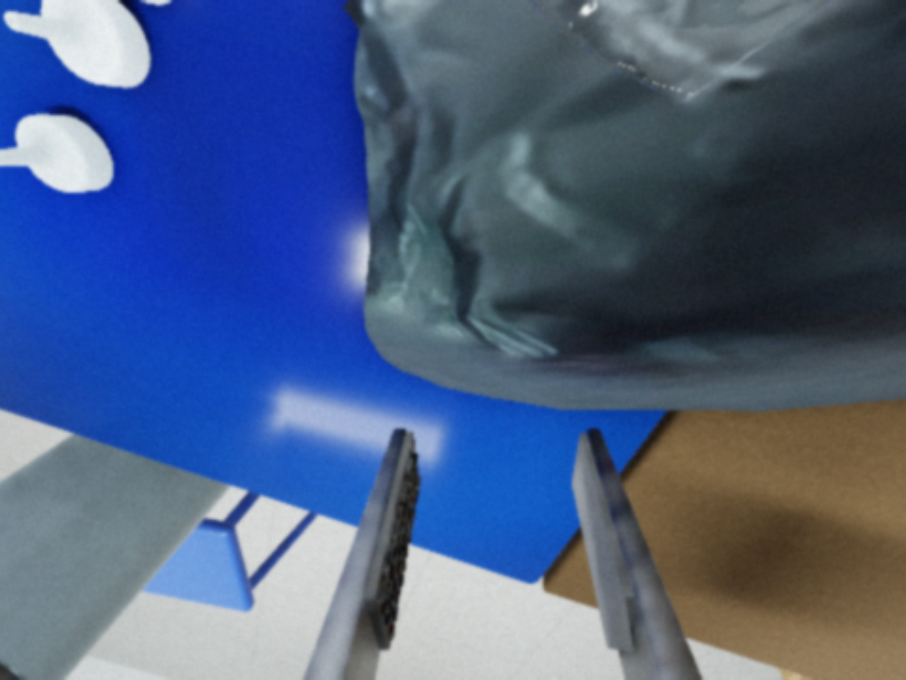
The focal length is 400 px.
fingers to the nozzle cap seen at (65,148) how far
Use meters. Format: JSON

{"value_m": 0.238}

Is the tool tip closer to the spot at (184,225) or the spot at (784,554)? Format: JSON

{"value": "spot at (184,225)"}

